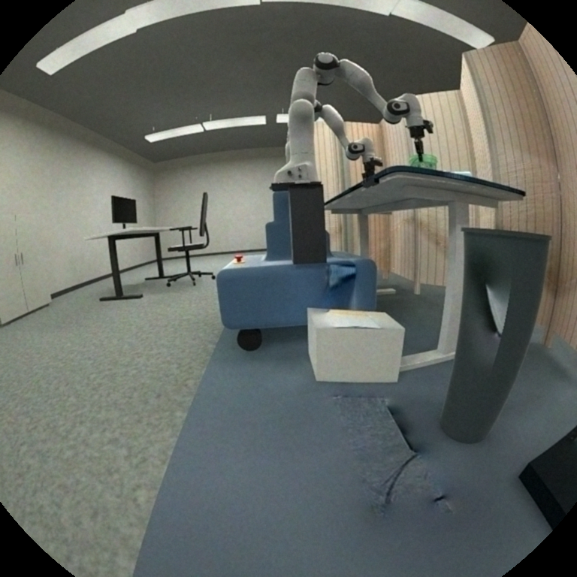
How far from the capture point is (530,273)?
12.67 inches

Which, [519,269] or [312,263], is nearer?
[519,269]

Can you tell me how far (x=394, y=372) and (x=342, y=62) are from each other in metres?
1.378

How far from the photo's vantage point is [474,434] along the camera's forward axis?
447 mm

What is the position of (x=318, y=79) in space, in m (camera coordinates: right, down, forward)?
(0.140, -0.989, 0.869)

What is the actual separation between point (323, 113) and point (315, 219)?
0.910 meters

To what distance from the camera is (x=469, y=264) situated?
0.446 meters

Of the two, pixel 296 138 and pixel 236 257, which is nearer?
pixel 296 138

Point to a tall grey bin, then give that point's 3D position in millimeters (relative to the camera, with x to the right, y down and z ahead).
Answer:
(496,295), at (426, 15, 379)

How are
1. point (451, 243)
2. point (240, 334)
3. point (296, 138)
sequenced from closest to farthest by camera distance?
point (451, 243) < point (296, 138) < point (240, 334)

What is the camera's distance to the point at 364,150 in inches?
52.11

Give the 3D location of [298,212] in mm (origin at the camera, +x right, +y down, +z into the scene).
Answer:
(41, -309, 969)

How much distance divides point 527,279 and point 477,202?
24.52 inches

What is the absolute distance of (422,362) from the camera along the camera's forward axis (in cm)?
87.8

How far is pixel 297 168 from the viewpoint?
0.923m

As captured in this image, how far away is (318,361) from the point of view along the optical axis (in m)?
0.867

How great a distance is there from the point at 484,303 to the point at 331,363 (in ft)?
1.871

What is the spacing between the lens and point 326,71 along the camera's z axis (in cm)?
82.1
